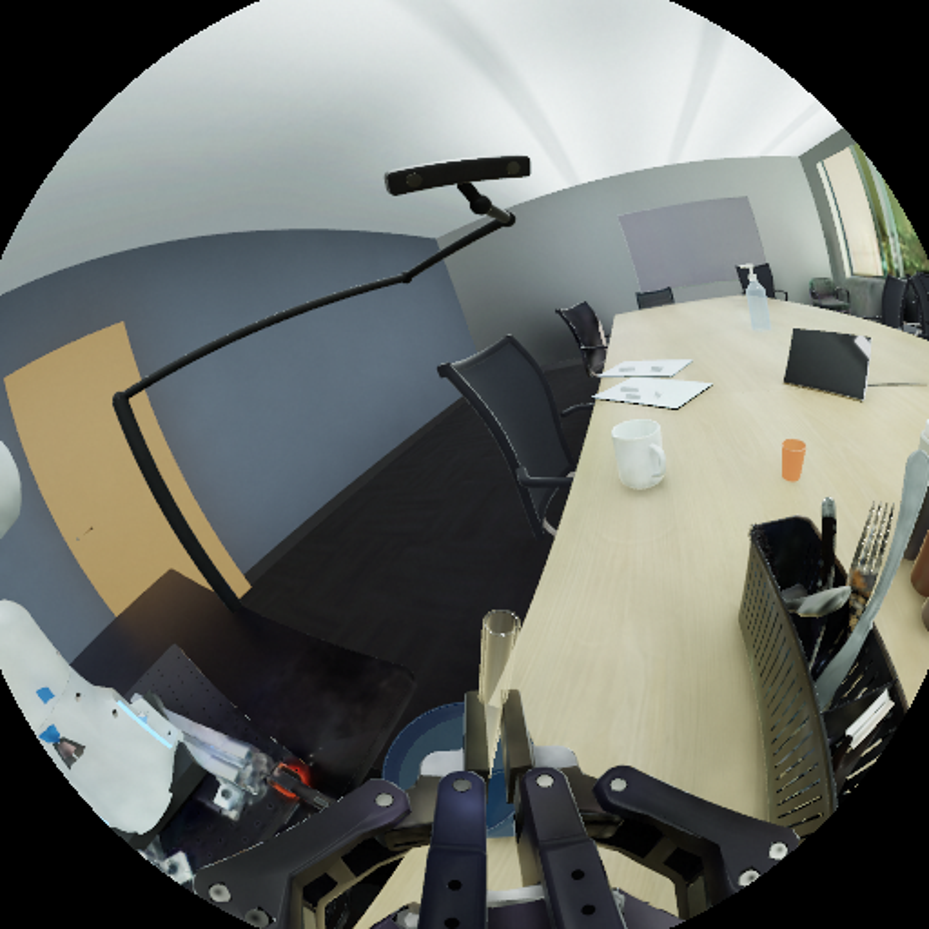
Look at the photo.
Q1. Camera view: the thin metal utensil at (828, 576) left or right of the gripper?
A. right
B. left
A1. A.

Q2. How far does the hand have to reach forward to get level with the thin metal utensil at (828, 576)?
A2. 1.6 centimetres

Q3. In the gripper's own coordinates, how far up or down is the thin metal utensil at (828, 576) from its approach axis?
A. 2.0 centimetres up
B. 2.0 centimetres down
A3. A.

